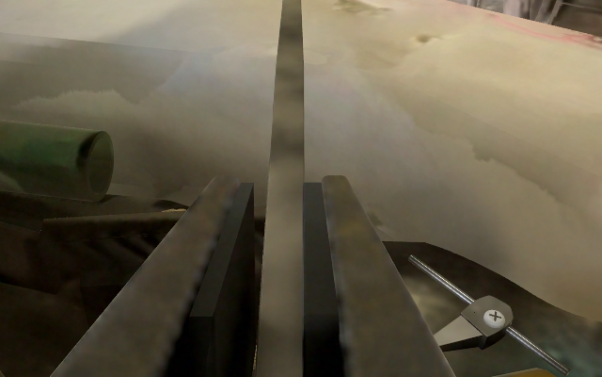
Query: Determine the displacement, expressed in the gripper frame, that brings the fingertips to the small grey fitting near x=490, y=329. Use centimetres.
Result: right by 8.0, down by 8.0 and forward by 14.3
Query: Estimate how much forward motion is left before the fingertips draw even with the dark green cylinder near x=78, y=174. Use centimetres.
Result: 20.3
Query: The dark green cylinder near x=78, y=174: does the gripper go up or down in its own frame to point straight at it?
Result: down
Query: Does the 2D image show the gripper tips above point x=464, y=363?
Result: Yes.
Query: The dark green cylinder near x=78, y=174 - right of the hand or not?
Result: No.
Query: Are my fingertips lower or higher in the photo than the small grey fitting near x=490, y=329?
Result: Higher.
